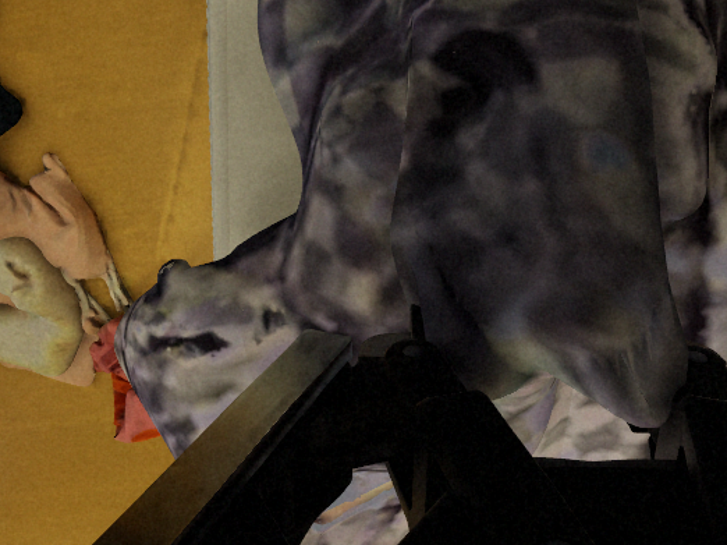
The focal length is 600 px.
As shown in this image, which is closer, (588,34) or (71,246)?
(588,34)

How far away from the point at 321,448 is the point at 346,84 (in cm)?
8.0

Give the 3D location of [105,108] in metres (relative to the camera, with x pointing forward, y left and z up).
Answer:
(0.472, 0.199, 0.128)

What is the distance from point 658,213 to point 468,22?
0.177ft

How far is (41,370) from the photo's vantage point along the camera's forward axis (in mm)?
586

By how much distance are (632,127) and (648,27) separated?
2.9 centimetres

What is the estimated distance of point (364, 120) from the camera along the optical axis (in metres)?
0.138

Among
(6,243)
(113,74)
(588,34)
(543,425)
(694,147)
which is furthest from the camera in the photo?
(6,243)

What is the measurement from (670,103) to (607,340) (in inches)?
2.19

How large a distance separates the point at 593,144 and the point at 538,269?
1.07 inches

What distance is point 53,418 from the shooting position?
0.685 metres

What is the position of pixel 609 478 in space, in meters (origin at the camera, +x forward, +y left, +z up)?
(0.092, -0.038, -0.032)

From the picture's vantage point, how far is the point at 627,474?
0.303 ft

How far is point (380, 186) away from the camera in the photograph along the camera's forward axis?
142mm

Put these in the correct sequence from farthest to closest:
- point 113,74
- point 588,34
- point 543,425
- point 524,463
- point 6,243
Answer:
point 6,243 > point 113,74 > point 543,425 > point 588,34 > point 524,463

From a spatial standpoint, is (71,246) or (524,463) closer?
(524,463)

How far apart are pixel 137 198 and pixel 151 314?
0.369m

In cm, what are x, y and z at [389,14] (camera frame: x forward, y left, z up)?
(13.9, -0.6, 6.2)

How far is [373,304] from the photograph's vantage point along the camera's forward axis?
0.165 m

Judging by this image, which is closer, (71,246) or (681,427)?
(681,427)

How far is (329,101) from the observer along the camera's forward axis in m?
0.139

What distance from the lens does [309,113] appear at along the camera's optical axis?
6.03 inches

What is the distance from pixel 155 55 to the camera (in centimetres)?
44.4
